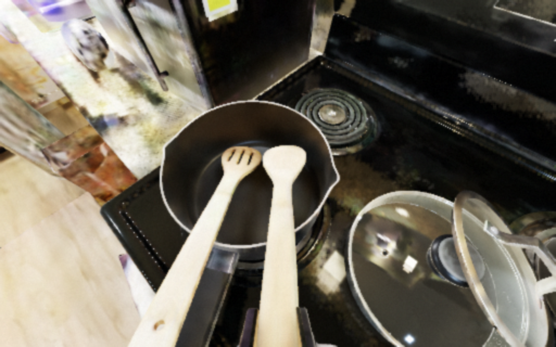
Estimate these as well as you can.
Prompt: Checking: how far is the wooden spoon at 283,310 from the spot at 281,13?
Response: About 52.1 cm.

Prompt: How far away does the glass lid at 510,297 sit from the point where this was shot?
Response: About 20.9 cm.

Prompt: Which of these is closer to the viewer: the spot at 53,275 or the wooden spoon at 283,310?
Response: The wooden spoon at 283,310.

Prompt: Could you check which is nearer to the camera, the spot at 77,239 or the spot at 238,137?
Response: The spot at 238,137.

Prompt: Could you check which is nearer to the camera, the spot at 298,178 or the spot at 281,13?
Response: The spot at 298,178.

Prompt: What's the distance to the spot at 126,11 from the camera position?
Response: About 35.1 cm.

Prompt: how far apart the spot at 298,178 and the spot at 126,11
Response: About 39.0 cm.

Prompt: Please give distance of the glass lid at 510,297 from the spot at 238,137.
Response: About 38.1 cm.

